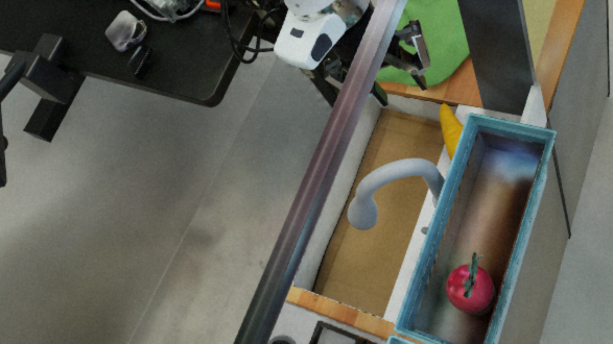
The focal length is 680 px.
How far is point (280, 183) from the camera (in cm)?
171.5
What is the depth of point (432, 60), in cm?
102.1
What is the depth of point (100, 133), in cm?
201.9
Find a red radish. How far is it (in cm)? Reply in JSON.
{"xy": [465, 278], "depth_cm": 71.1}
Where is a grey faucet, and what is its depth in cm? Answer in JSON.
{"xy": [367, 219], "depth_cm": 80.3}
